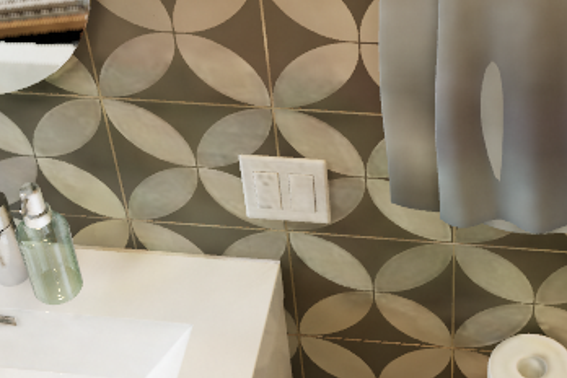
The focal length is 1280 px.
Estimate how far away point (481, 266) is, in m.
1.736
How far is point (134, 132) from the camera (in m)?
1.657
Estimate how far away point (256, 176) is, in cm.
166.9
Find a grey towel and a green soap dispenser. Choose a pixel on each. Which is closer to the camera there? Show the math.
Grey towel: pixel (535, 119), depth ~ 143.2 cm
Green soap dispenser: pixel (59, 279), depth ~ 171.6 cm
Depths: 143.2 < 171.6
Closer: grey towel
